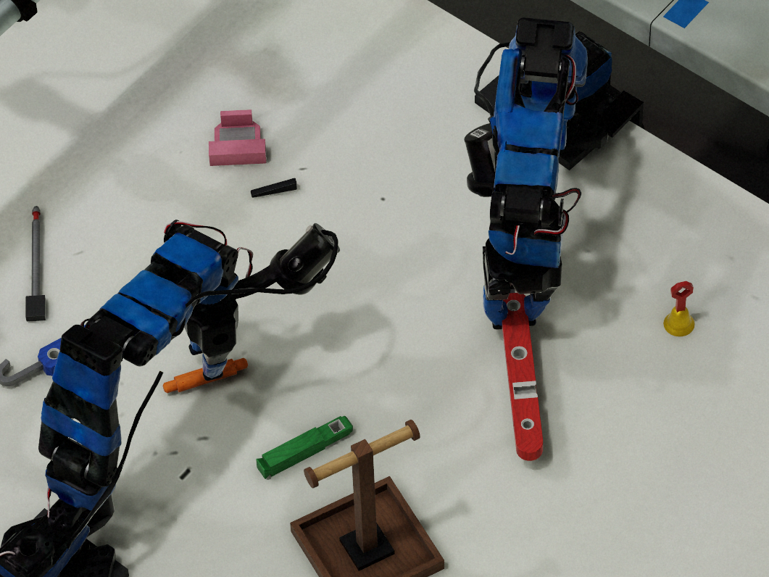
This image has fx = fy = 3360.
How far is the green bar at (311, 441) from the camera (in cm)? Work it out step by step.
Actual size ≈ 9.5 cm
Endpoints: (258, 469), (350, 422)
Size in the image = √((350 − 258)² + (469 − 422)²) = 103 px
Depth = focal length × actual size / size in the image = 3360 × 9.5 / 103 = 309.9 cm
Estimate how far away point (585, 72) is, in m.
3.07
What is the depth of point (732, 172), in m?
4.11
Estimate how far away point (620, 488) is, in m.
2.98
